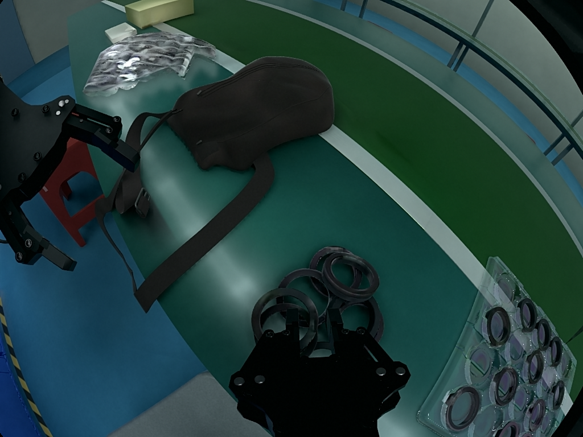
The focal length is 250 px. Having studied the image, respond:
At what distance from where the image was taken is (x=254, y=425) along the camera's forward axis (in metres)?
0.503

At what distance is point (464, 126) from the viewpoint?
463 millimetres

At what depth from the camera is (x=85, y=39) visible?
54.3 cm

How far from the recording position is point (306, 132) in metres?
0.337

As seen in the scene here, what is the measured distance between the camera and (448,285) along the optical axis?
26.5 cm

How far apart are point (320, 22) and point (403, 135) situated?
1.958 ft

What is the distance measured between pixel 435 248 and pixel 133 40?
0.821 metres

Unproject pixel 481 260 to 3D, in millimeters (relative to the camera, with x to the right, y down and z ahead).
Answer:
(279, 62, 289)

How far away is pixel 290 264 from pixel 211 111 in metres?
0.213

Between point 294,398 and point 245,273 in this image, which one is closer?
point 294,398

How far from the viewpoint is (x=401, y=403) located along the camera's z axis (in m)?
0.193

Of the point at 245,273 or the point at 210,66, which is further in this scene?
the point at 210,66

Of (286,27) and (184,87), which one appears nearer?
(184,87)

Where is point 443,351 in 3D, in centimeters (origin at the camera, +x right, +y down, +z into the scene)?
(17.6, 15.4, 22.3)

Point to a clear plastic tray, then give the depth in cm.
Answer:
(472, 370), 20.9 cm

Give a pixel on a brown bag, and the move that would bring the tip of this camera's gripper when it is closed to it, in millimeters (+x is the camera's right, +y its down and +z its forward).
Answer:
(242, 117), offset (-77, -197, 119)

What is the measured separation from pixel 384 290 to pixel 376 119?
298 millimetres

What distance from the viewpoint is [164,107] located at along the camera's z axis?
13.91 inches

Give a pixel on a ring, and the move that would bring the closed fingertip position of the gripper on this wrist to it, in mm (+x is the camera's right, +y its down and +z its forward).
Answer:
(312, 326), offset (2, 18, 18)

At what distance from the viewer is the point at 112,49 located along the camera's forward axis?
0.423 meters
